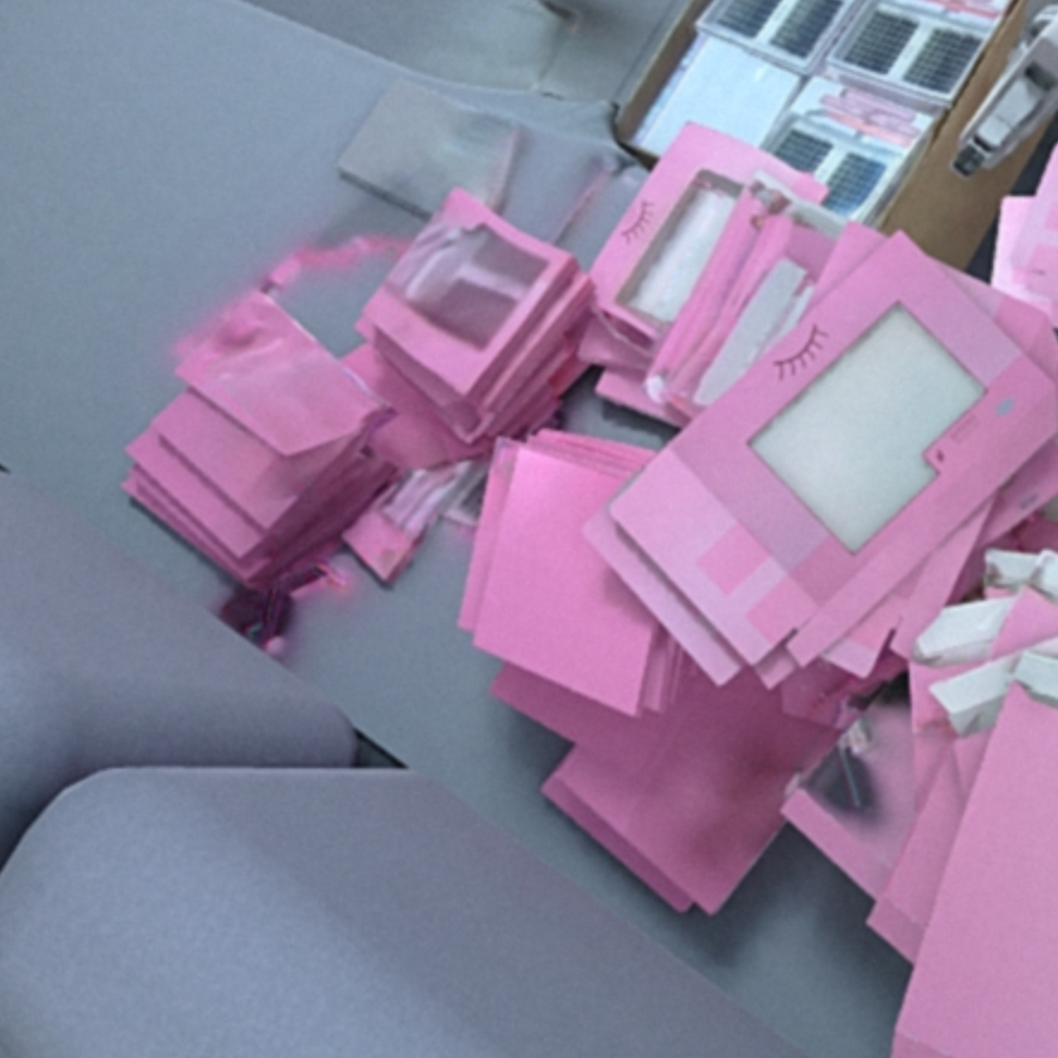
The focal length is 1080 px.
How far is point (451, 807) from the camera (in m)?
0.927
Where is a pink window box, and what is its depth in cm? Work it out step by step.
Location: (786, 463)
Edge pixels: (690, 600), (990, 318)
Size in the image = √((990 − 690)² + (600 − 318)²) = 412 px
True size ≈ 30.4 cm
Depth = focal length × true size ÷ size in the image = 1080 × 30.4 ÷ 412 = 79.7 cm
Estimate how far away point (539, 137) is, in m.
1.214
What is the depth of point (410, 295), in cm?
105.1
